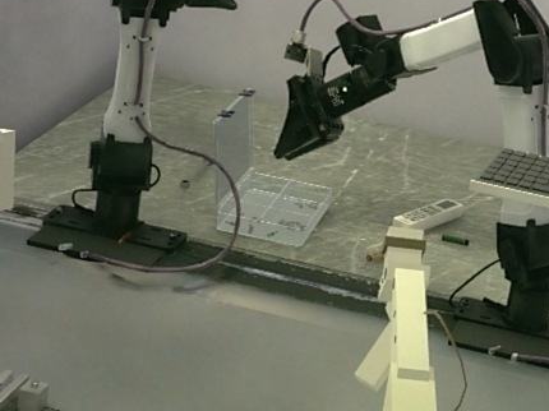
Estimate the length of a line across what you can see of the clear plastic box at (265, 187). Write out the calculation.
Physical size ≈ 22.2 cm
Opposite edges: (214, 121), (306, 239)
Size in pixels = √((306 − 214)² + (239 − 121)²) = 150 px
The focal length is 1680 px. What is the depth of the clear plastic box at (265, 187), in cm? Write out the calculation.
Depth = focal length × physical size ÷ size in pixels = 1680 × 22.2 ÷ 150 = 248.6 cm
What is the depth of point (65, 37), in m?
2.88
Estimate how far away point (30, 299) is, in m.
2.19
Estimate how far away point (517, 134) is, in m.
2.30
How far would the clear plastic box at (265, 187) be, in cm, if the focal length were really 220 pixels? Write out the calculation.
Depth = focal length × physical size ÷ size in pixels = 220 × 22.2 ÷ 150 = 32.6 cm
